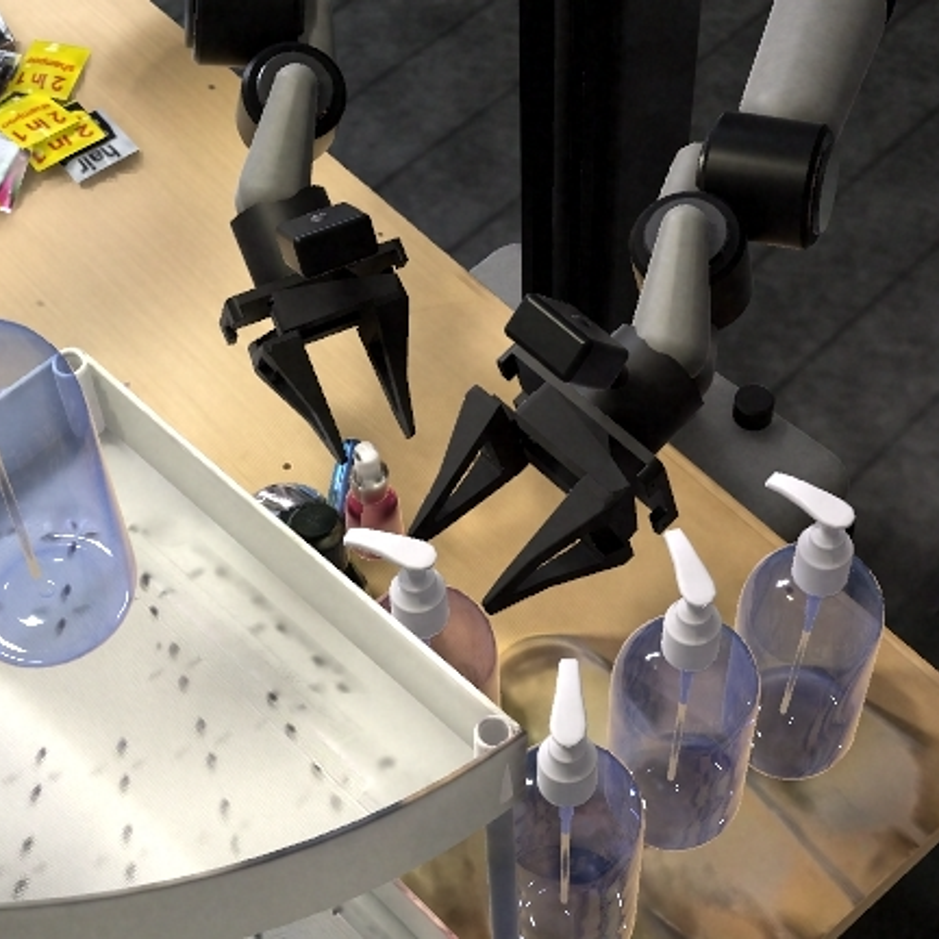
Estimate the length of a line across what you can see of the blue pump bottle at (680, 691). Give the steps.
Actual size ≈ 7.1 cm
Opposite edges: (611, 678), (758, 706)
Size in pixels = √((758 − 611)² + (706 − 678)²) = 150 px
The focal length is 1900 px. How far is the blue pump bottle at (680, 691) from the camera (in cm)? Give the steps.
Distance = focal length × actual size ÷ size in pixels = 1900 × 7.1 ÷ 150 = 89.9 cm
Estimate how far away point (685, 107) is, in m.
1.55
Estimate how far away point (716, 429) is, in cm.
187.1
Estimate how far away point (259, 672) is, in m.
0.73
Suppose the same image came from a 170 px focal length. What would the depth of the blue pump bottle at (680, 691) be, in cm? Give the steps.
Distance = focal length × actual size ÷ size in pixels = 170 × 7.1 ÷ 150 = 8.0 cm
